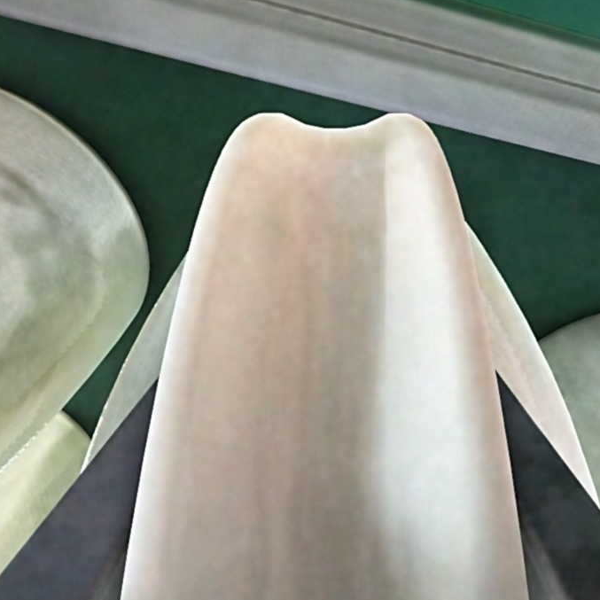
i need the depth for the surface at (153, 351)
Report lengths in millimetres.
101 mm
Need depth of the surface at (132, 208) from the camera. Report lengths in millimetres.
204 mm
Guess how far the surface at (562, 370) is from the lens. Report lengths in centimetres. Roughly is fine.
20 cm
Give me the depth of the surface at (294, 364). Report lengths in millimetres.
31 mm
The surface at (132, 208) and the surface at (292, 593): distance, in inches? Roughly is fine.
8 in
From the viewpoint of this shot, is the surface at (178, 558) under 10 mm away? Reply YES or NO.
NO
